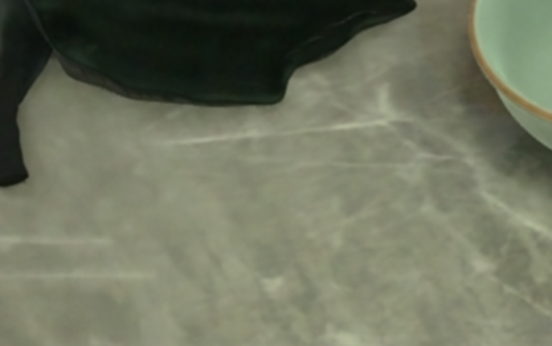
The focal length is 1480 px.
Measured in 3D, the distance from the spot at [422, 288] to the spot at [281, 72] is 13 centimetres.
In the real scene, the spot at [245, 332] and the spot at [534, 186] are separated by 13 centimetres, point to point.
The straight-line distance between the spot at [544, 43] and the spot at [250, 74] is 12 centimetres.
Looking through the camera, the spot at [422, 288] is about 55 centimetres away.
